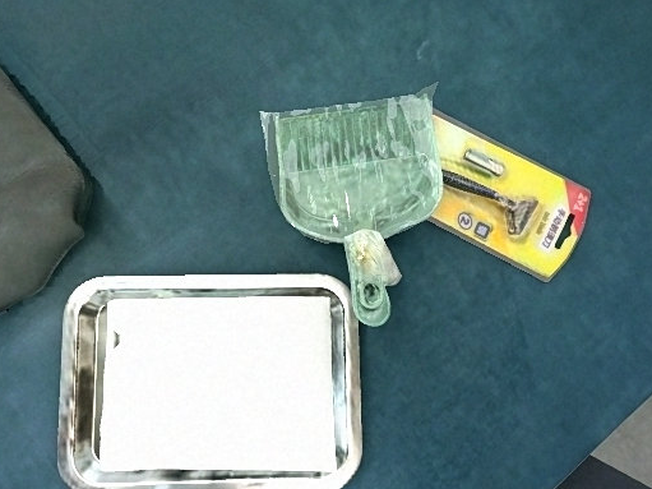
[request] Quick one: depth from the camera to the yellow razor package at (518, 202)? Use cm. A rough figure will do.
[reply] 34
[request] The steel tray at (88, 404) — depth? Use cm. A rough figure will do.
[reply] 27
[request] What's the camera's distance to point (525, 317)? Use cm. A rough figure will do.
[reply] 33
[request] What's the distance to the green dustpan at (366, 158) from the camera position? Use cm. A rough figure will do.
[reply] 30
